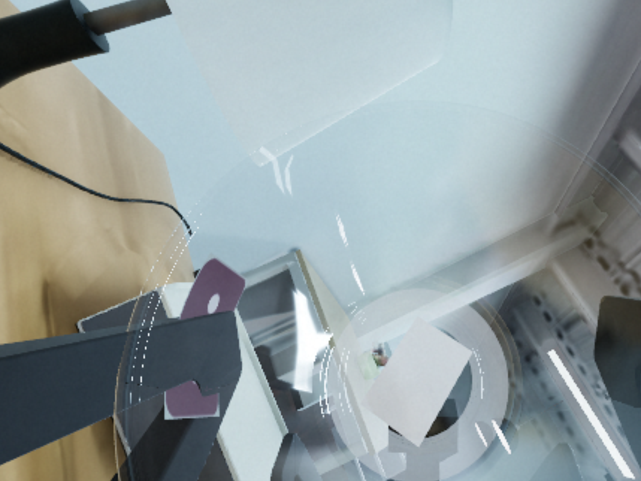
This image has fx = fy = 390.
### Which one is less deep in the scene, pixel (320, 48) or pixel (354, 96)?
It's pixel (320, 48).

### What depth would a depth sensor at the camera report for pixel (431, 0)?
Roughly 23.3 centimetres.

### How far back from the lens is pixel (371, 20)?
Pixel (371, 20) sits about 22.7 centimetres away.

